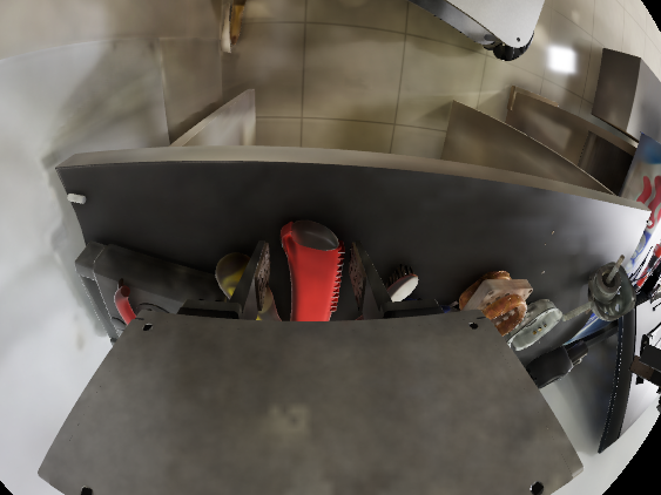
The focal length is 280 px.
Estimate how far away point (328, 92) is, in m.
0.773
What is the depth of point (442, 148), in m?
0.869
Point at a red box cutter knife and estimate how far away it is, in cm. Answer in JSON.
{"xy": [324, 256], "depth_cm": 18.7}
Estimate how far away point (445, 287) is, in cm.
23.2
